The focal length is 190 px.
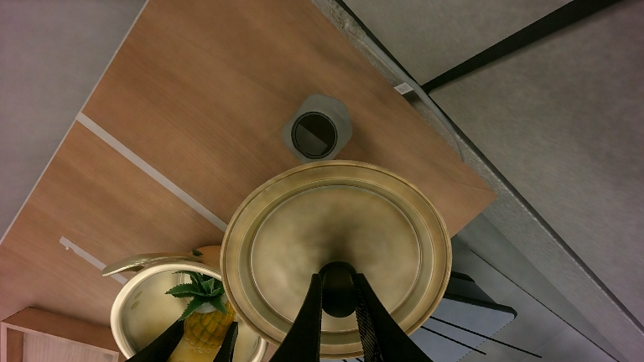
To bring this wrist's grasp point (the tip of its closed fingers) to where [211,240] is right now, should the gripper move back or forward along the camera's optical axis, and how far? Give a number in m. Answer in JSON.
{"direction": "forward", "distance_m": 0.127}

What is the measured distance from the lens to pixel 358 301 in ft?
0.37

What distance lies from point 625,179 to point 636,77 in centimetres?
7.3

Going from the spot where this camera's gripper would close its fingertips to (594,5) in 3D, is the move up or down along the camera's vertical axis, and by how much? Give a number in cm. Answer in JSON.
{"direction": "up", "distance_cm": 13.3}

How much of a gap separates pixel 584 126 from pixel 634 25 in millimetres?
55

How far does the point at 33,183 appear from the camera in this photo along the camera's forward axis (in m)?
0.24

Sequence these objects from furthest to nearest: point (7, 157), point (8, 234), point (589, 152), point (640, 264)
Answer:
point (8, 234), point (7, 157), point (640, 264), point (589, 152)

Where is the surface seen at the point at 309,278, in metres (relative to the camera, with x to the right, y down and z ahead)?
(-0.009, 0.072, 0.139)

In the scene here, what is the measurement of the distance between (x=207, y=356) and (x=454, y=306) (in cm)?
94.7

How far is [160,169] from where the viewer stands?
23.6cm

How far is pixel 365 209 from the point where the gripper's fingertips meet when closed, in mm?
53

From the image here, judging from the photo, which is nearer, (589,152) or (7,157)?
(589,152)

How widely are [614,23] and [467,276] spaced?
1280mm

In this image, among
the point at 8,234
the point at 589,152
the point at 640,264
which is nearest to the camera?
the point at 589,152

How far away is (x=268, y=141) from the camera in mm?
228

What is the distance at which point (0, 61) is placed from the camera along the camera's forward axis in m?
0.15

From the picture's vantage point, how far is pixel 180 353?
0.24 meters

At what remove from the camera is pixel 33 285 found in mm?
271

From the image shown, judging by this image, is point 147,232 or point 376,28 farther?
point 147,232

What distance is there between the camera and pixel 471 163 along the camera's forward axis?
223 millimetres

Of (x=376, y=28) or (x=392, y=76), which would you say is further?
(x=392, y=76)

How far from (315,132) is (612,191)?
0.33 meters

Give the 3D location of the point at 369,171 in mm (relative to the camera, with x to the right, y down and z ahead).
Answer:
(30, -6, 121)

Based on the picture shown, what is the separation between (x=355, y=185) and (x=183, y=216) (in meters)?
0.24

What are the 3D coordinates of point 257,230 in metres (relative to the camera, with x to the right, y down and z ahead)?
(-0.047, 0.037, 0.139)

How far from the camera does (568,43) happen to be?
0.08 meters

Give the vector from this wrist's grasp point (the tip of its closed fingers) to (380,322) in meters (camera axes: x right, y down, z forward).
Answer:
(0.016, -0.002, -0.040)
